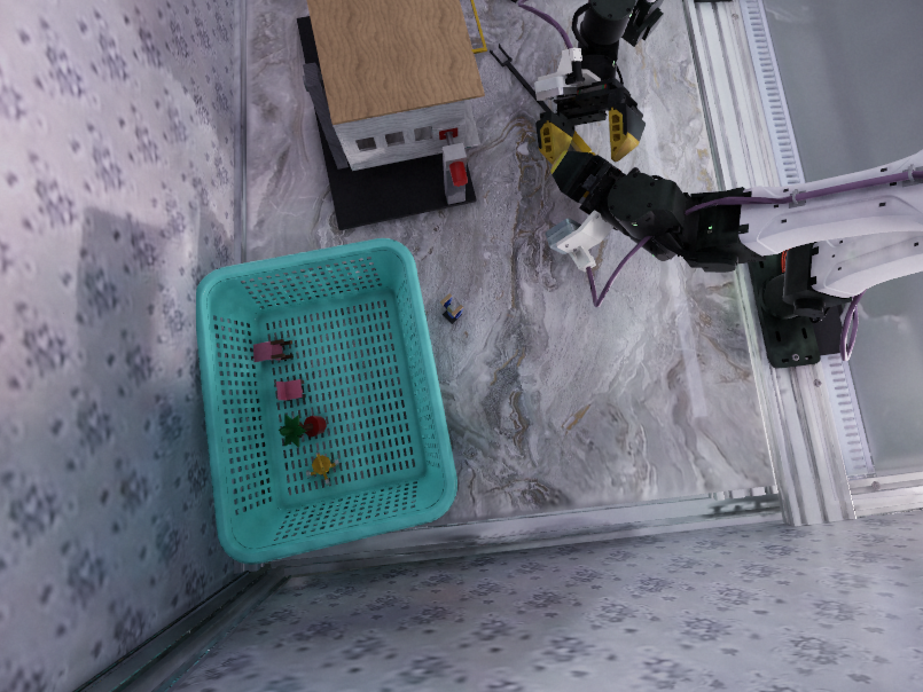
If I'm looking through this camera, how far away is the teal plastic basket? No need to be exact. Approximately 0.72 m
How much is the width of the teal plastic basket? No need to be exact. Approximately 0.27 m
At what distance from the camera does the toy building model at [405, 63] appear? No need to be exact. Approximately 0.67 m
